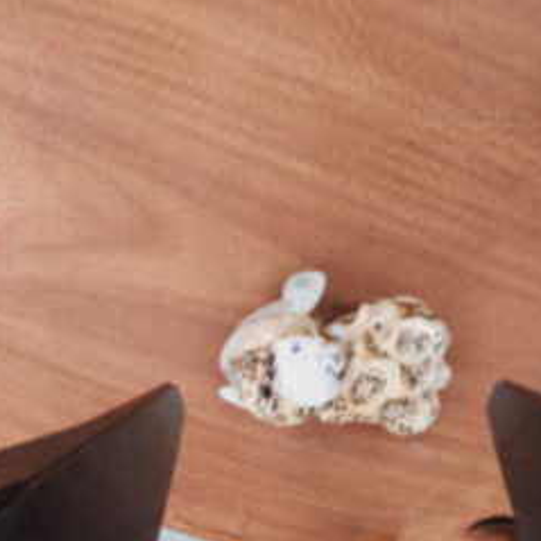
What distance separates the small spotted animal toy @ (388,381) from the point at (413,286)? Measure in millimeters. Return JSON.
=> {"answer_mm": 35}
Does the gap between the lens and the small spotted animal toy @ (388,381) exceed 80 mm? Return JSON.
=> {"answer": true}
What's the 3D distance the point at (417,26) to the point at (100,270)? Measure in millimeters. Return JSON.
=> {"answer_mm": 123}
